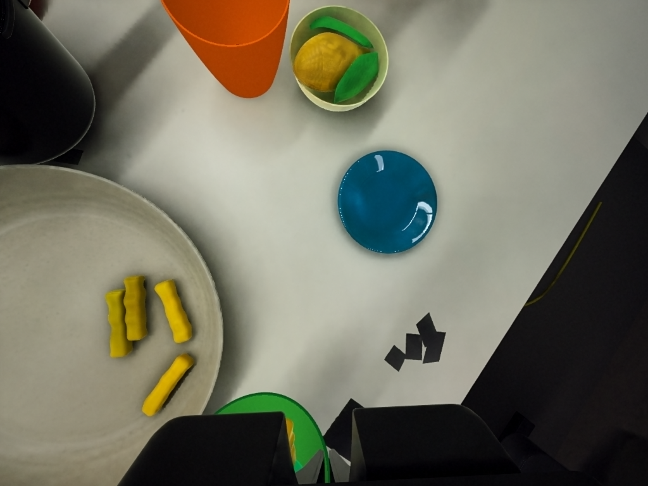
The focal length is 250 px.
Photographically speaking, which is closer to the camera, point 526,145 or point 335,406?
point 335,406

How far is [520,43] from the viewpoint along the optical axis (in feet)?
0.878

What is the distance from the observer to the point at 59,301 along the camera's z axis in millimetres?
203

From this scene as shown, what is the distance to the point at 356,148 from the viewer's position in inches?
9.59

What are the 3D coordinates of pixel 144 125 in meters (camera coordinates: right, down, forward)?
(-0.157, -0.102, 0.217)

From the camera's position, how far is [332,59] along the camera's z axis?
183 millimetres

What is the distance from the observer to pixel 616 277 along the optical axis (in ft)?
3.971

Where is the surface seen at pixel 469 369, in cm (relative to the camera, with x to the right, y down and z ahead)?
(15.3, 13.3, 26.2)

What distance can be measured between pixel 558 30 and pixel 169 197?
0.443 meters

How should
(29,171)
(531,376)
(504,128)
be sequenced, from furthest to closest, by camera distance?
(531,376) > (504,128) > (29,171)

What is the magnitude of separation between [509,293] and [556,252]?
0.073m

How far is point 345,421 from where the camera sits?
24.4 cm

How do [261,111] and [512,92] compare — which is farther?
[512,92]

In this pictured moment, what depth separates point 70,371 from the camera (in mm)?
205

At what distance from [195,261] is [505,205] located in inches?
12.30

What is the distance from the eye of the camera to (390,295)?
0.249 meters

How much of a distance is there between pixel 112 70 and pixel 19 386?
0.272 metres

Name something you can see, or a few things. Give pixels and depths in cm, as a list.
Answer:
- yellow stick (114, 300): 19.8 cm
- teal disc (388, 202): 24.7 cm
- yellow toy food (333, 54): 18.2 cm
